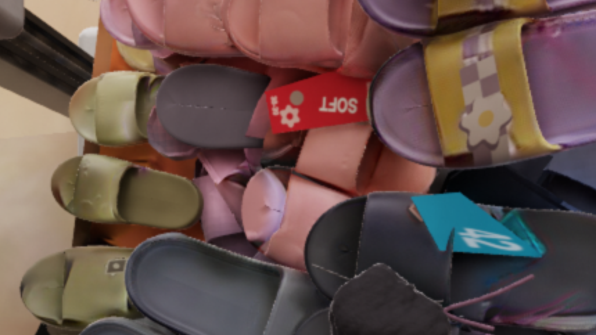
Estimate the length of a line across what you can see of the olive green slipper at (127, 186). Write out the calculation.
Actual span ≈ 8.1 cm
Edge pixels: (123, 224), (131, 162)
Span in pixels = √((131 - 123)² + (224 - 162)²) = 63 px
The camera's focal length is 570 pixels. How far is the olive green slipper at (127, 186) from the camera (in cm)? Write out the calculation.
Depth = focal length · actual span / span in pixels = 570 · 8.1 / 63 = 73.3 cm
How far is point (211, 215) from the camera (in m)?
0.73
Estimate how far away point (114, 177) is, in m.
0.73
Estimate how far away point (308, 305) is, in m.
0.50
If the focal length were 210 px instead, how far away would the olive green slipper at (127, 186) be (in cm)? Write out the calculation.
Depth = focal length · actual span / span in pixels = 210 · 8.1 / 63 = 27.0 cm
